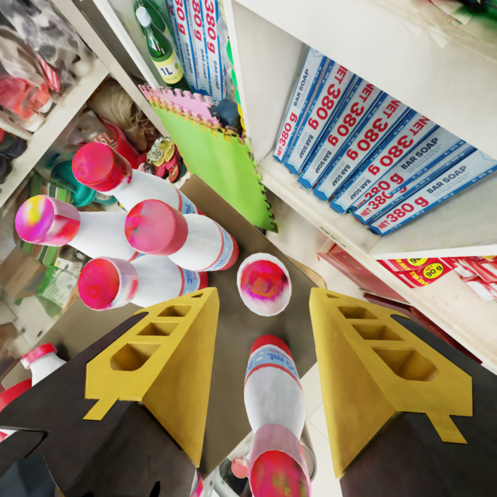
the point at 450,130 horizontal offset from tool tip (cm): right: 18.4
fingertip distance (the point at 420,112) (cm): 25.2
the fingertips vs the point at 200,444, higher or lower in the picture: higher
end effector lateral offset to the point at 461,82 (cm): right: 16.2
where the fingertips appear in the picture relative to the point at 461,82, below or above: below
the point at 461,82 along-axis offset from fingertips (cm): 14.1
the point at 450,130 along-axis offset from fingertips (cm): 15.7
